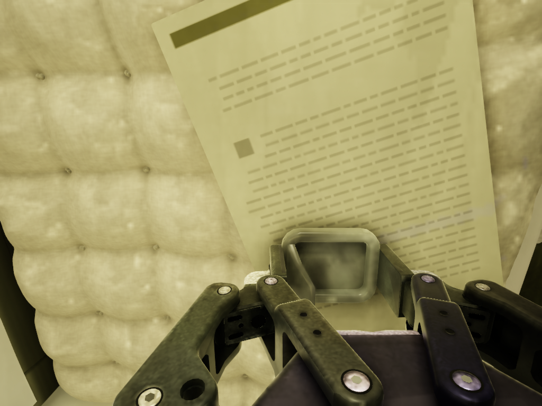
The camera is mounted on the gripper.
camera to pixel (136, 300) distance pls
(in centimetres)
24.8 cm
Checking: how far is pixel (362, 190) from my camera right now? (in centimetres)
15.7 cm
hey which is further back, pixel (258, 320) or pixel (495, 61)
pixel (495, 61)
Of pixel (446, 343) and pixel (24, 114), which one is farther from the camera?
pixel (24, 114)
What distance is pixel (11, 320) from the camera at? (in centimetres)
29.7 cm
